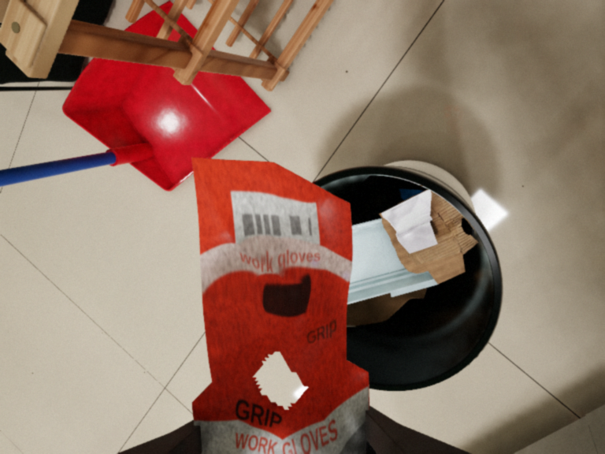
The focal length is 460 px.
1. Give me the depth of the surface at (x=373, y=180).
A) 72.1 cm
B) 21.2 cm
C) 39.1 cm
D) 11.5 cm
A) 72.1 cm
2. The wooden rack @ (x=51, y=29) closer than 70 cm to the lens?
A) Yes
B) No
A) Yes
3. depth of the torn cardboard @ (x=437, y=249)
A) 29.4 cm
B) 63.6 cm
B) 63.6 cm
